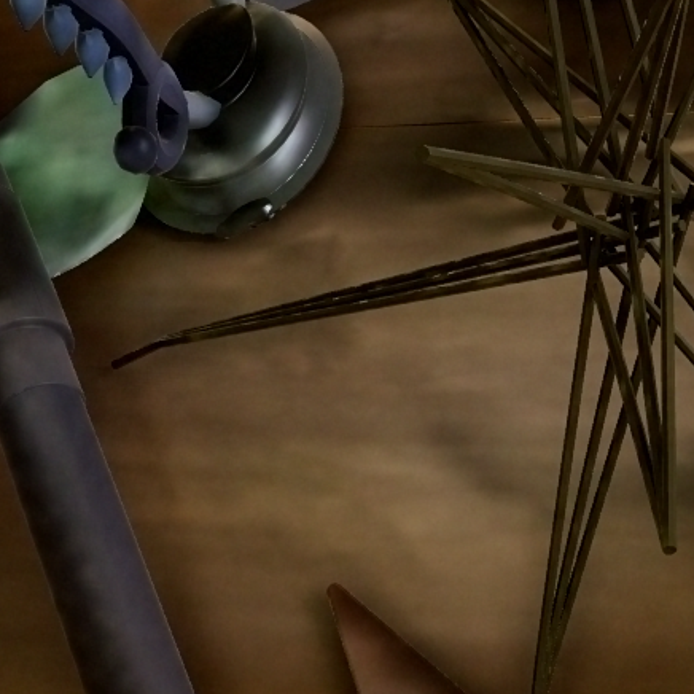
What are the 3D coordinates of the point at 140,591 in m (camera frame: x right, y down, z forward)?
(-0.047, 0.056, 0.394)

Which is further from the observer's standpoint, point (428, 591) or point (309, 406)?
point (309, 406)

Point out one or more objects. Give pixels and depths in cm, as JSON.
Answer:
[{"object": "star ornament", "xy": [484, 167], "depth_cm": 25.4}]

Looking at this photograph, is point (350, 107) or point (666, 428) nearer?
point (666, 428)

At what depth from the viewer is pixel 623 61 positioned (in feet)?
1.562

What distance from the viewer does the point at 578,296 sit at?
438 millimetres

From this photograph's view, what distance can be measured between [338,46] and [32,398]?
155mm

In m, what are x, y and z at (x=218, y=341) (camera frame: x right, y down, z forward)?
(-0.035, -0.002, 0.466)

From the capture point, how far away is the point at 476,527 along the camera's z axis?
1.347ft

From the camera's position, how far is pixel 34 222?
50.3cm

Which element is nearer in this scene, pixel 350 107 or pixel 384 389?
pixel 384 389

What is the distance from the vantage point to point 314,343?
455 millimetres

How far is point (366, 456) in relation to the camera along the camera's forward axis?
431 millimetres

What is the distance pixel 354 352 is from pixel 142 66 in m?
0.091

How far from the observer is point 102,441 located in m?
0.459

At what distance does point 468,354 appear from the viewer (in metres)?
0.438

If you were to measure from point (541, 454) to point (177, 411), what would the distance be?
0.331ft

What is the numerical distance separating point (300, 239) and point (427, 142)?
4.5cm
